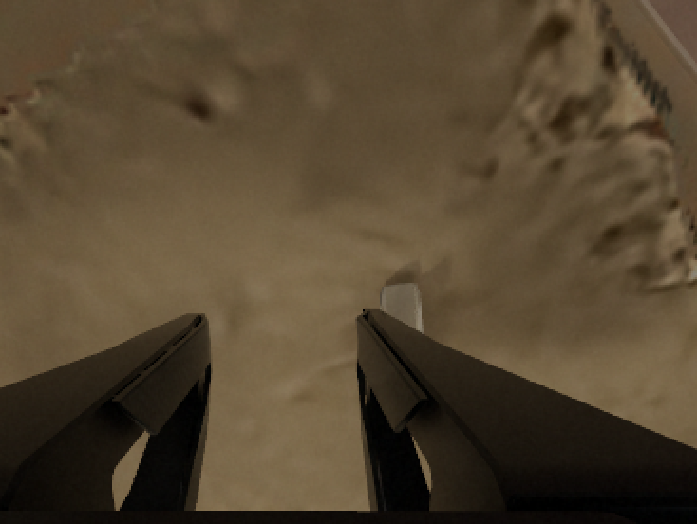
true distance the surface at [183, 380] to the surface at [376, 469] ... 3.8 centimeters
measured depth of the surface at [376, 469] ... 10.7 centimeters
estimated depth of the surface at [90, 471] ... 6.3 centimeters
depth reading for the surface at [183, 380] ... 9.2 centimeters
the surface at [424, 346] ↔ the surface at [187, 492] distance ... 4.8 centimeters
distance from camera to the surface at [411, 352] ... 8.8 centimeters
estimated depth of the surface at [187, 492] ... 10.2 centimeters
point-to-point distance the surface at [433, 352]–the surface at [411, 352] ... 0.3 centimeters
